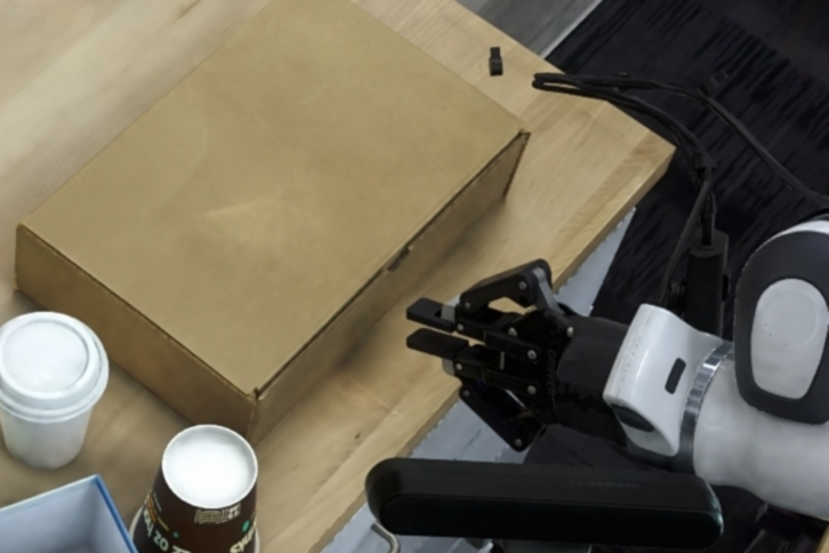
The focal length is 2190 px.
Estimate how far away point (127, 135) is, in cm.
155.5
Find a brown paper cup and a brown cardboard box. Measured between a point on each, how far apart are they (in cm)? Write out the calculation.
Brown paper cup: at (200, 544), depth ≈ 140.8 cm
Brown cardboard box: at (182, 262), depth ≈ 150.3 cm
Offset in the image plane ≈ 18.6 cm
Depth offset = 150.3 − 140.8 = 9.5 cm
Distance = √(offset in the image plane² + depth offset²) = √(18.6² + 9.5²) = 20.9 cm
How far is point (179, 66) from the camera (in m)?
1.706
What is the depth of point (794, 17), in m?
3.008
